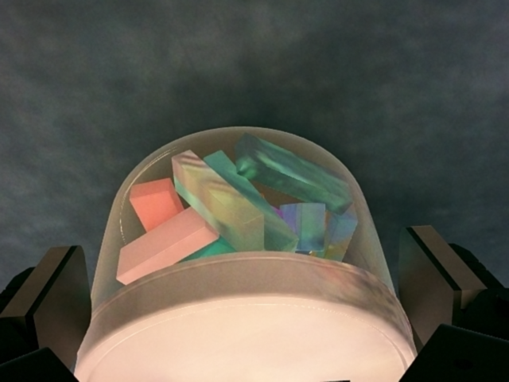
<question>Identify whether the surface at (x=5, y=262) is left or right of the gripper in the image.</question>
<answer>left</answer>
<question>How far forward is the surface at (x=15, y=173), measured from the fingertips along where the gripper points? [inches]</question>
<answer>2.3</answer>
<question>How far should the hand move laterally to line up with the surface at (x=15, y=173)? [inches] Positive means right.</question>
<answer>-3.1</answer>
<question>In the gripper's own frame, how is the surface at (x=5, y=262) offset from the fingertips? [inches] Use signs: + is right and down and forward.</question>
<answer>(-3.7, 1.4, 3.1)</answer>
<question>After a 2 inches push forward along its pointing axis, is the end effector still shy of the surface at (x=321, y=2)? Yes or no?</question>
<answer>No</answer>
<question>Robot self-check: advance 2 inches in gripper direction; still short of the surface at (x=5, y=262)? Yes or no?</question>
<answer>Yes</answer>
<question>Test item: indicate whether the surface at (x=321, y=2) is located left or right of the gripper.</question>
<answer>right</answer>
